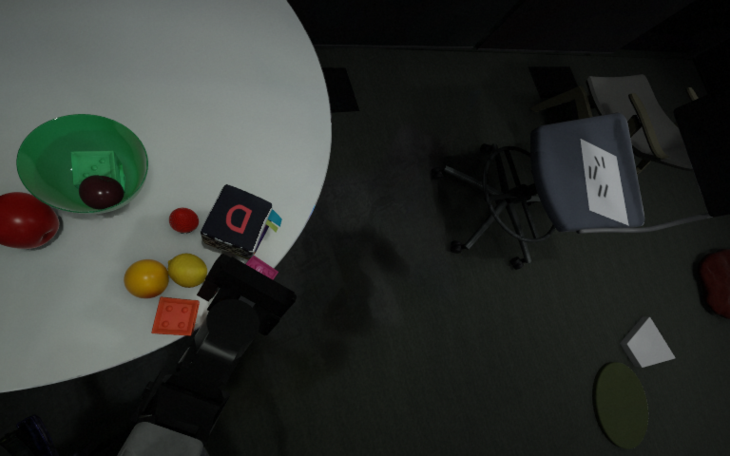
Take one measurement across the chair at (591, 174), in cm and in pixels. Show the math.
Physical span ≈ 49.6 cm
Edges: (577, 119), (607, 232)
Apparent span = √((607 − 577)² + (232 − 119)²) = 117 px
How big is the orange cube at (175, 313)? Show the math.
Physical span ≈ 5.5 cm
Edges: (173, 335), (177, 298)
Apparent span = √((177 − 173)² + (335 − 298)²) = 37 px
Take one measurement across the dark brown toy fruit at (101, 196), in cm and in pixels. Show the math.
Physical span ≈ 5.0 cm
Edges: (101, 175), (101, 209)
Apparent span = 209 − 175 = 34 px
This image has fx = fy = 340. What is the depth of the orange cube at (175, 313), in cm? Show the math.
Distance = focal length × physical span / apparent span = 340 × 5.5 / 37 = 50.5 cm
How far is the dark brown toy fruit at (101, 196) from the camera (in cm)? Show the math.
Distance = focal length × physical span / apparent span = 340 × 5.0 / 34 = 50.0 cm
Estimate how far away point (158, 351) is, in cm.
114.6
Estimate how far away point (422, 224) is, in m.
1.700
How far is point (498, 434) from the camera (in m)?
1.599
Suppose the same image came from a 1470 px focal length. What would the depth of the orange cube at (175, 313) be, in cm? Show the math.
Distance = focal length × physical span / apparent span = 1470 × 5.5 / 37 = 218.5 cm
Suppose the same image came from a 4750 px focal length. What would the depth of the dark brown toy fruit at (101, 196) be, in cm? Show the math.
Distance = focal length × physical span / apparent span = 4750 × 5.0 / 34 = 698.5 cm
